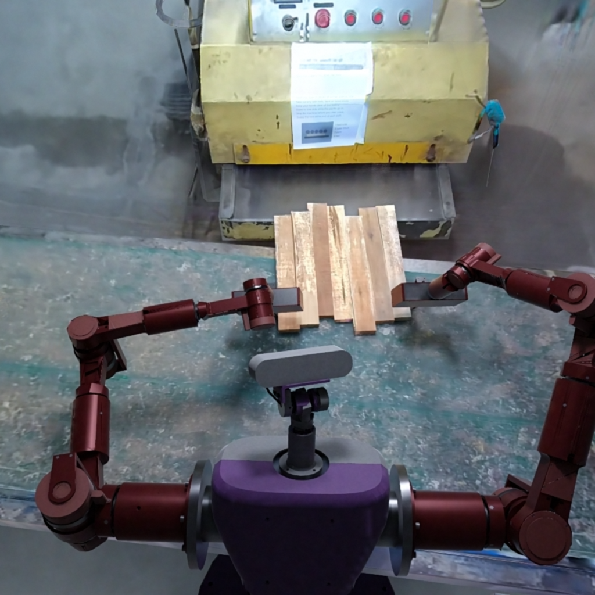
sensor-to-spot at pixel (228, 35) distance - 164 centimetres
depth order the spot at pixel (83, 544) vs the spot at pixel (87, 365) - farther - the spot at pixel (87, 365)
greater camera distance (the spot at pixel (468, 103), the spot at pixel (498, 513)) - the spot at pixel (468, 103)
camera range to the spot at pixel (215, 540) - 102 centimetres
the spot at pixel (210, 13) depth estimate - 169 centimetres
